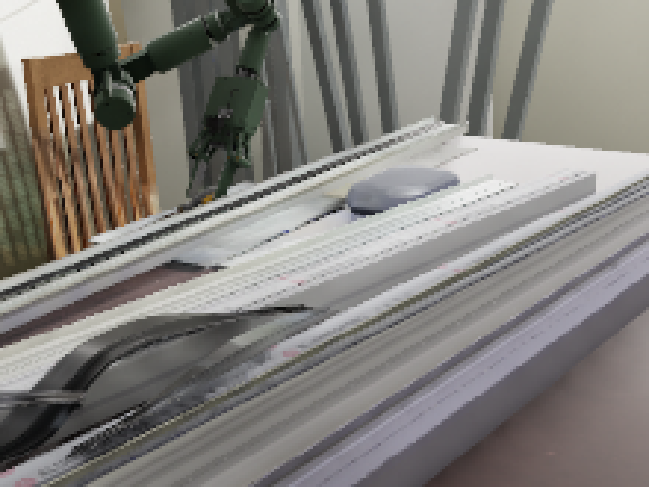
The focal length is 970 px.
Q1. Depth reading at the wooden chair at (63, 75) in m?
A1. 2.4 m

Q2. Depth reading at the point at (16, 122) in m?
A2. 2.5 m

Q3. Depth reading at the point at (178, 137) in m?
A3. 3.4 m

